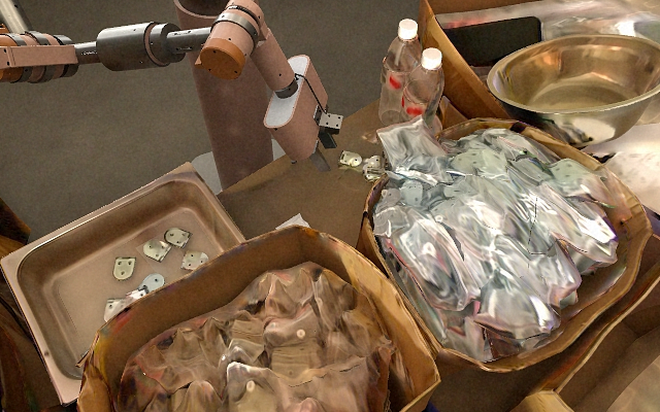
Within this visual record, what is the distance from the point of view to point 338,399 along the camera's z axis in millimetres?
576

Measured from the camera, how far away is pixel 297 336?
0.615 meters

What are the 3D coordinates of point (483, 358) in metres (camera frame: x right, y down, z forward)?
(0.179, 0.179, 0.599)

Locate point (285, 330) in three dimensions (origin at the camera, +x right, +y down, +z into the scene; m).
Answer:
(-0.054, 0.150, 0.618)

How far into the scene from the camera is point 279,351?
0.601 meters

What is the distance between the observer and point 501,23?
887mm

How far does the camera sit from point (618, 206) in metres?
0.672

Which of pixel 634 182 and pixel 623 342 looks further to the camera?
pixel 623 342

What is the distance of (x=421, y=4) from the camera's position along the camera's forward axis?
88.8cm

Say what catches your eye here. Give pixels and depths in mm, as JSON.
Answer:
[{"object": "hinge", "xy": [348, 162], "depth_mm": 977}, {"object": "filled plastic bag", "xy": [505, 301], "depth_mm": 582}]

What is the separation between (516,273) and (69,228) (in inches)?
26.15

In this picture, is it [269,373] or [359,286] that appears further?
[359,286]

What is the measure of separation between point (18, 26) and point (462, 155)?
2.114ft

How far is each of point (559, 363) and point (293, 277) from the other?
0.329 m

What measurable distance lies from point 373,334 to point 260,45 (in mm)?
399

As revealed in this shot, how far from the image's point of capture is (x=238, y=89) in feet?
3.972

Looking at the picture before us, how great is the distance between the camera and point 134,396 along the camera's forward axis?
57.9 cm

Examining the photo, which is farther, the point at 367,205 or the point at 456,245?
the point at 367,205
